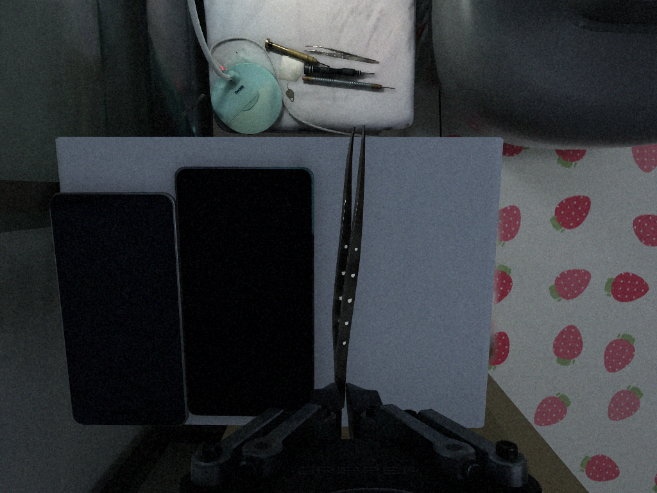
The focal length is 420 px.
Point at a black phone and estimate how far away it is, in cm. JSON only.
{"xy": [260, 232], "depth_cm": 25.3}
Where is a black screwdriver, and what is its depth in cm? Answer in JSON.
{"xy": [324, 70], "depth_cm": 72.3}
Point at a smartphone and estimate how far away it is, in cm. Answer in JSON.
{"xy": [116, 330], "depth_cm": 26.4}
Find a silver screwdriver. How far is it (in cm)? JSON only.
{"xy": [318, 80], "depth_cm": 73.0}
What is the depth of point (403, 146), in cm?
25.1
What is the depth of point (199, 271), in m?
0.257
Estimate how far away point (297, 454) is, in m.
0.121
